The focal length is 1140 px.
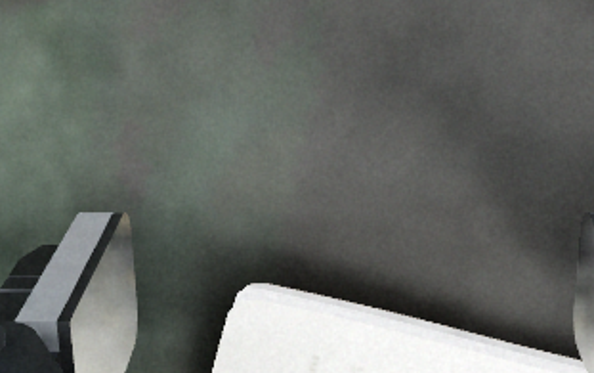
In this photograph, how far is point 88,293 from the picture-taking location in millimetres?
145

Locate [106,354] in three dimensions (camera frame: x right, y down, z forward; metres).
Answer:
(-0.026, 0.023, 0.155)

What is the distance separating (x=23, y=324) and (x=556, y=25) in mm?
89

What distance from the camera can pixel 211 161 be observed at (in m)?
0.188

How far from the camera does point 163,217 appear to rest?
7.58 inches

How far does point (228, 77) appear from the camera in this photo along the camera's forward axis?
0.181m

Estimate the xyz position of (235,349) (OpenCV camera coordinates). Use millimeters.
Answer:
(-10, 27, 187)

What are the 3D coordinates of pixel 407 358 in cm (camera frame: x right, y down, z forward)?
(1.8, 2.8, 18.4)

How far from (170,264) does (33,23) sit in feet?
0.151

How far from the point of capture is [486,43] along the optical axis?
173mm

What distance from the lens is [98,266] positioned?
151 millimetres

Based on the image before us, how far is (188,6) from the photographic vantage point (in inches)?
6.95

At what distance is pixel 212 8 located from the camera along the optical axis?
6.95 inches

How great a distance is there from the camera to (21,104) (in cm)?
18.6
